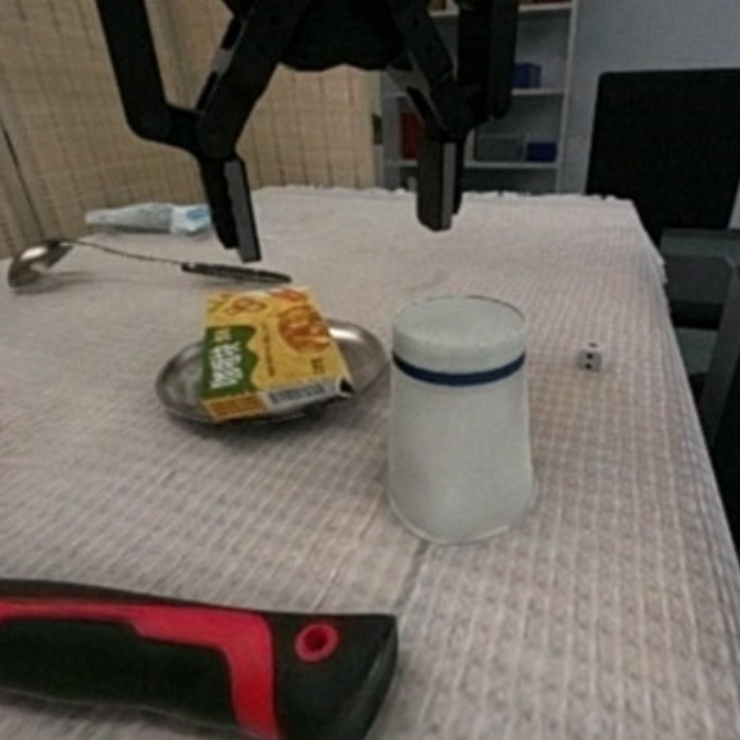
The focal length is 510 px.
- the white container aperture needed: 5.7cm.
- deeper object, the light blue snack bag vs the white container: The light blue snack bag.
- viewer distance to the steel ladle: 52.2cm.
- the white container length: 10.4cm.
